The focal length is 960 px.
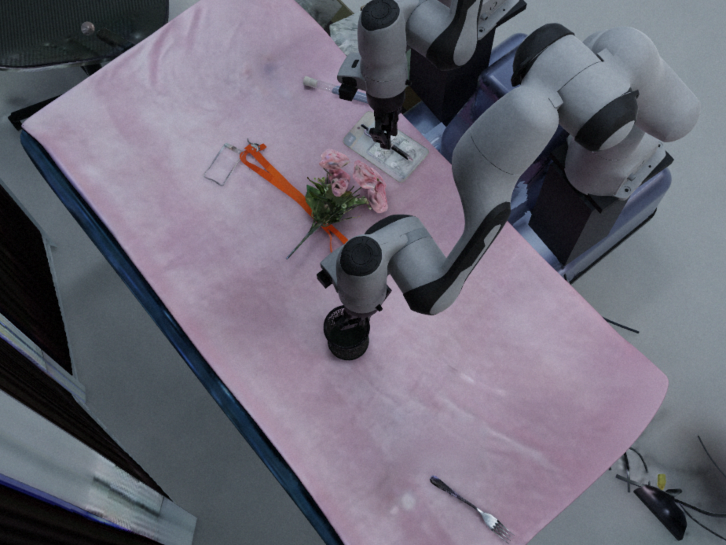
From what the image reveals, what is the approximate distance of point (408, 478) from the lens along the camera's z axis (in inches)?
73.26

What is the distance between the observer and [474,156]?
147.1 centimetres

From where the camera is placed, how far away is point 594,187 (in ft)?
6.650

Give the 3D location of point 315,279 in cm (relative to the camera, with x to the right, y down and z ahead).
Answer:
(-10.0, 1.5, 200.8)

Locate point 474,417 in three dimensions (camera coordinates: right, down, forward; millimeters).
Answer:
(221, 286, 1901)

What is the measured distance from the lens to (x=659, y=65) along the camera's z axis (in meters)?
1.556

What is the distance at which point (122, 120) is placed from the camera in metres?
2.148

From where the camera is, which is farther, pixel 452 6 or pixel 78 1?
pixel 78 1

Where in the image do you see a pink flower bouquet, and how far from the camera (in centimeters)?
(328, 209), 204.6 centimeters

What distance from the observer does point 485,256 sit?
6.627ft

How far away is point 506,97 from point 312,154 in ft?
2.442

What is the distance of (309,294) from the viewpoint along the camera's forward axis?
199.6cm

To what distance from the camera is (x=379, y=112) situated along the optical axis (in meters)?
1.840

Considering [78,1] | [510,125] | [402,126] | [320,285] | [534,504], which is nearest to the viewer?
[510,125]

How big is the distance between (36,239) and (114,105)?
0.655 meters

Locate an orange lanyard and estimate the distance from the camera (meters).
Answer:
[255,149], 2.108 meters

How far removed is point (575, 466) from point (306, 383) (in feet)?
1.806

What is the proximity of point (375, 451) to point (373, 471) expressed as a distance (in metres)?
0.040

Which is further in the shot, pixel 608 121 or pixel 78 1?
pixel 78 1

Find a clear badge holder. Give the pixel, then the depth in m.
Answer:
(217, 174), 2.095 m
